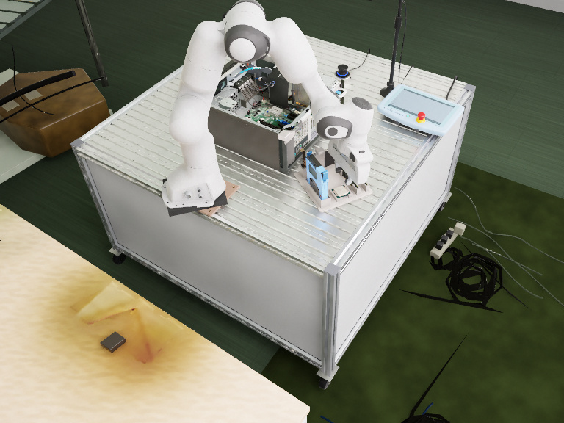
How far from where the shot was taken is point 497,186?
117.68 inches

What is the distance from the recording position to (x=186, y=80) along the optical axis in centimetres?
157.3

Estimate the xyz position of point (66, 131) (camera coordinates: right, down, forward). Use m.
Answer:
(-1.245, -0.464, 3.175)

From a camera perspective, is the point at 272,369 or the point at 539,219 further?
the point at 539,219

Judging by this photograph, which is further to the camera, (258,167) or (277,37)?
(258,167)

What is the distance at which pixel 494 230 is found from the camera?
2772mm

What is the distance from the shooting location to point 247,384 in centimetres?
149.5

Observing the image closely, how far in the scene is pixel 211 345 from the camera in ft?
5.19

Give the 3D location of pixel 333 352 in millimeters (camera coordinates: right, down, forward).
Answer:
(193, 533, 2074)

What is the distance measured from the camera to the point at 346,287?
1921mm

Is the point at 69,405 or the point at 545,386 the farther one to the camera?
the point at 545,386

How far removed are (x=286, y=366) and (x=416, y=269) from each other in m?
0.80

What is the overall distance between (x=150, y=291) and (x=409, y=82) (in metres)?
1.52

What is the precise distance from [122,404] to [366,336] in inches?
47.69

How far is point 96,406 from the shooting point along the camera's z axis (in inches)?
57.74

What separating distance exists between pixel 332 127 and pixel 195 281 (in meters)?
1.03

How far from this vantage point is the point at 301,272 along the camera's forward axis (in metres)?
1.81

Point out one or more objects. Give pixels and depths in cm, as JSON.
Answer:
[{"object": "pendant", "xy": [416, 112], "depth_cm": 216.6}]
